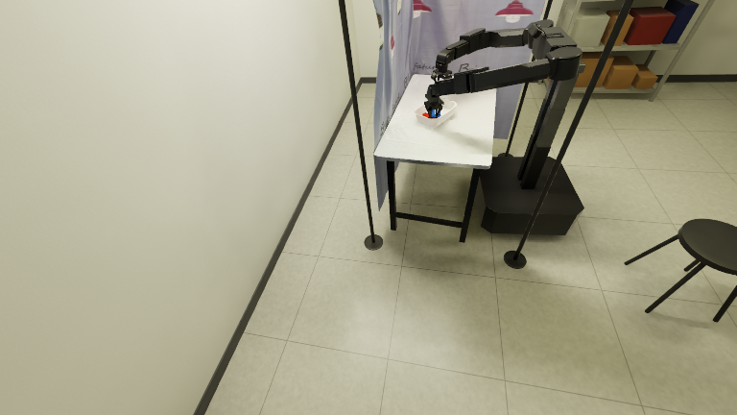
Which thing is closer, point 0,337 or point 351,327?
point 0,337

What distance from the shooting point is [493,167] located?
90.62 inches

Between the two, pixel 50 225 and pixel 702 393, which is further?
pixel 702 393

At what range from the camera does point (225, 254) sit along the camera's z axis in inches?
64.38

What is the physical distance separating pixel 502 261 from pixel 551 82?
43.88 inches

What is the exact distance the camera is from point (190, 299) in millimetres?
1420

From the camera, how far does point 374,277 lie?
79.81 inches

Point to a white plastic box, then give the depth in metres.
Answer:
[448,105], 1.972 metres

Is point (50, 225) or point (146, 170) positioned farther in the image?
point (146, 170)

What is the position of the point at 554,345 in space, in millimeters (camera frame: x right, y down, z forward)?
(999, 741, 1635)

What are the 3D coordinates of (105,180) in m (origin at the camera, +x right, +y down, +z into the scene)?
(-0.875, -0.091, 1.009)

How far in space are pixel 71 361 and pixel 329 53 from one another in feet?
9.197

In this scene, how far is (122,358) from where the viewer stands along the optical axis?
43.99 inches

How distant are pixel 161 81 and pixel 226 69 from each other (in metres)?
0.417

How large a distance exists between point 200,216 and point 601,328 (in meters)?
2.181

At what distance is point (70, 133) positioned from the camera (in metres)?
0.904

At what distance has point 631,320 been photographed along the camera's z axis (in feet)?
5.533

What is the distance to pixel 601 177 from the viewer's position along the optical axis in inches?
97.31
